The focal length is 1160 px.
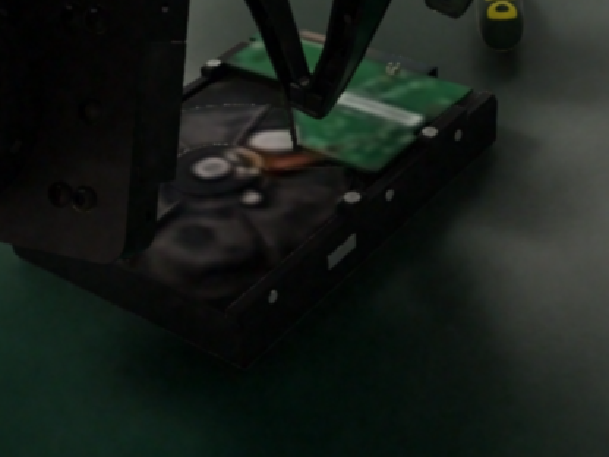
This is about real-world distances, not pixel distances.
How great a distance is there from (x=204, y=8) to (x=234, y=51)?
0.337 ft

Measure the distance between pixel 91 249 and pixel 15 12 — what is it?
0.053 metres

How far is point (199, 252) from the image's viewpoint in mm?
345

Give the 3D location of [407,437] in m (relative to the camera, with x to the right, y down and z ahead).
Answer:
(0.028, 0.056, 0.312)

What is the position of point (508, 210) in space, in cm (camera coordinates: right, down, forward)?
(6.9, -0.6, 39.1)

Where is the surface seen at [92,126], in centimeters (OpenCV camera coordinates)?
(-4.5, -2.1, 24.3)

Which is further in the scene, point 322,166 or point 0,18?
point 322,166

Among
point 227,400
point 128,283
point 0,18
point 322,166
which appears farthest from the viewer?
point 322,166

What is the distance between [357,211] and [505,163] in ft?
0.270

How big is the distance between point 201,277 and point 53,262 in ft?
0.196

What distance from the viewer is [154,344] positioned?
0.349 meters

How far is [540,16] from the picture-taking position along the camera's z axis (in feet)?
1.653

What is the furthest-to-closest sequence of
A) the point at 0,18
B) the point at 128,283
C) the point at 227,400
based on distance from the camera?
1. the point at 128,283
2. the point at 227,400
3. the point at 0,18

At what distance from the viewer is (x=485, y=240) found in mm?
379

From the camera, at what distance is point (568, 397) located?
0.320m

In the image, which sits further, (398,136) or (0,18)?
(398,136)

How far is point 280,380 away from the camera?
13.10 inches

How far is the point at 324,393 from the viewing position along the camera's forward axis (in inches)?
12.88

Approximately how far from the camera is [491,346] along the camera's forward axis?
338 mm

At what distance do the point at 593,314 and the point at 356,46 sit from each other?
0.106 metres

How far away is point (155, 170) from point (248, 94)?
0.586ft

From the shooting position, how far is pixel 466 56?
0.480m
